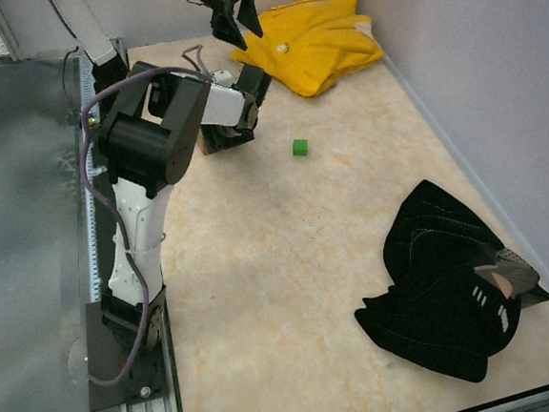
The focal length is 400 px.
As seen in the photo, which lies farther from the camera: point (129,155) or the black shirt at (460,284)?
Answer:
black shirt at (460,284)
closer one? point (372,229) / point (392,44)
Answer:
point (372,229)
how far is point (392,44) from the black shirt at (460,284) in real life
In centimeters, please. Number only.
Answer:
75.5
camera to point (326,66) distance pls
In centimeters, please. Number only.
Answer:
107.0
